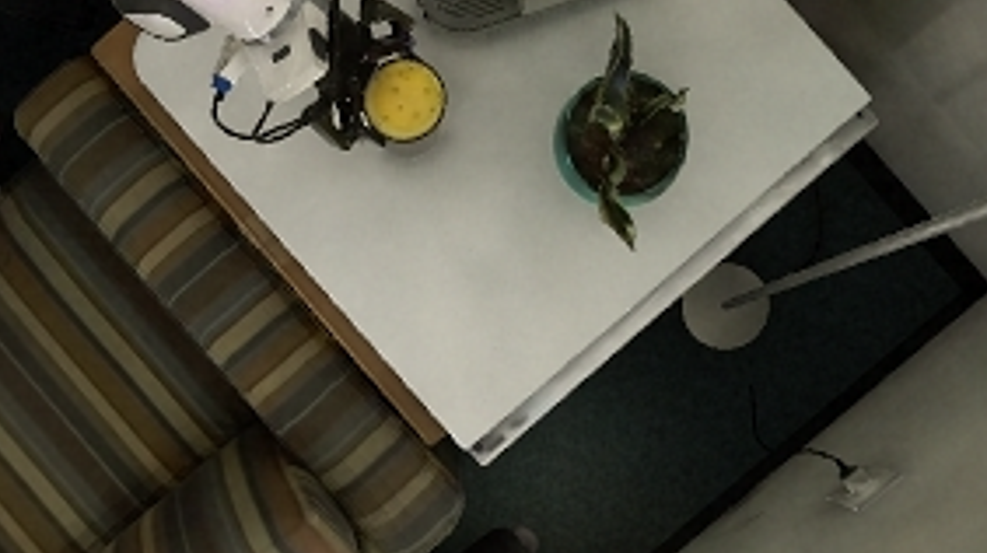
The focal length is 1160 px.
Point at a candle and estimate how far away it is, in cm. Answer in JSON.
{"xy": [390, 99], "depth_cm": 122.2}
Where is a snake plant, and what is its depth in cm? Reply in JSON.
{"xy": [600, 127], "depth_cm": 121.5}
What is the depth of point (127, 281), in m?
1.58
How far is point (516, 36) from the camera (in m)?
1.31
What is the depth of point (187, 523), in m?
1.40
